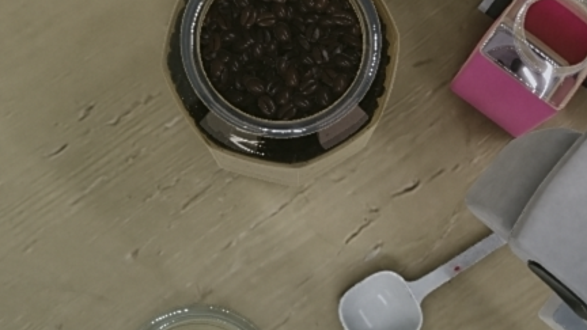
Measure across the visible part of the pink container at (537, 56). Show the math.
Physical span ≈ 5.6 cm
Edge pixels: (493, 23), (578, 87)
Span in pixels = √((578 - 493)² + (87 - 23)²) = 106 px
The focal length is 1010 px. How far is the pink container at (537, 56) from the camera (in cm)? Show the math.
Depth = focal length · physical span / span in pixels = 1010 · 5.6 / 106 = 53.4 cm
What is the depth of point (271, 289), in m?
0.590
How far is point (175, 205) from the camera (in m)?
0.592
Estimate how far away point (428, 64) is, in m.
0.629
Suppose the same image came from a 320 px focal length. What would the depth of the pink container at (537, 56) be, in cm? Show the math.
Depth = focal length · physical span / span in pixels = 320 · 5.6 / 106 = 16.9 cm
